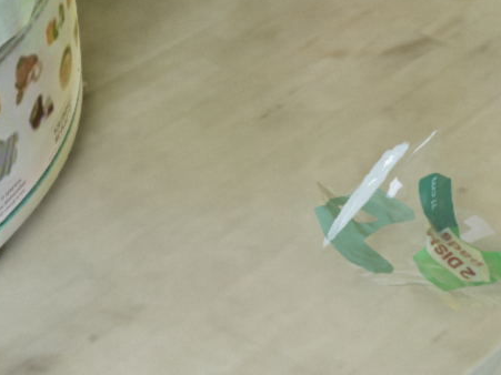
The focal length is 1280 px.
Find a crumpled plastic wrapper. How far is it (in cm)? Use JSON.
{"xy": [439, 254], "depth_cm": 68.4}
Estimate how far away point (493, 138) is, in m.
0.80
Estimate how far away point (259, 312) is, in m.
0.69
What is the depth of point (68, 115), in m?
0.78
